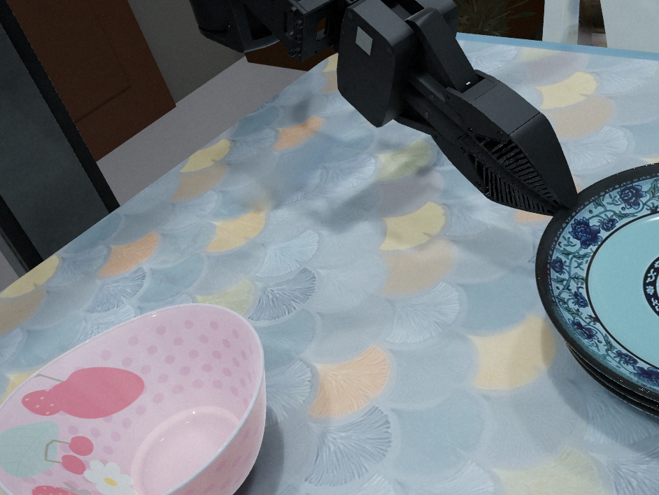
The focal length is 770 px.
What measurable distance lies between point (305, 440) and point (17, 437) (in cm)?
15.4

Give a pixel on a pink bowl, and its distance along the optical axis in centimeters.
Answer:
(96,449), 43.5 centimeters

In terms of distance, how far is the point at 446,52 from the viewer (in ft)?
1.48

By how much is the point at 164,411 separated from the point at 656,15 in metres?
0.62

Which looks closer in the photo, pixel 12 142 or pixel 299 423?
pixel 299 423

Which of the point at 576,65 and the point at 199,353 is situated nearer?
the point at 199,353

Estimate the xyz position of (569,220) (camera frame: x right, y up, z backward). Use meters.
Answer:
(0.136, 0.015, -0.440)

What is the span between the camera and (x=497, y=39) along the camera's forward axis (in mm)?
764

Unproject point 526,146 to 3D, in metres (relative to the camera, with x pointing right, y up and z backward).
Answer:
(0.109, 0.056, -0.429)

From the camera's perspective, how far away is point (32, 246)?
0.96 metres

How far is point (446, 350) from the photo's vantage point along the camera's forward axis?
45.7cm

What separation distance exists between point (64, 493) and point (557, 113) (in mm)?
459

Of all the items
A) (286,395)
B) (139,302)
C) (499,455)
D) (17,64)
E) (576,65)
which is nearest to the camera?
(499,455)

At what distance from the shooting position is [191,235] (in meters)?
0.65

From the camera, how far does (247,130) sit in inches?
30.35

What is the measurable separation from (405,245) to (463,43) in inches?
12.51

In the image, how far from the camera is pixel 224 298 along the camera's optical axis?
22.14 inches

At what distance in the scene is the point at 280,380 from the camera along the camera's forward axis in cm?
47.8
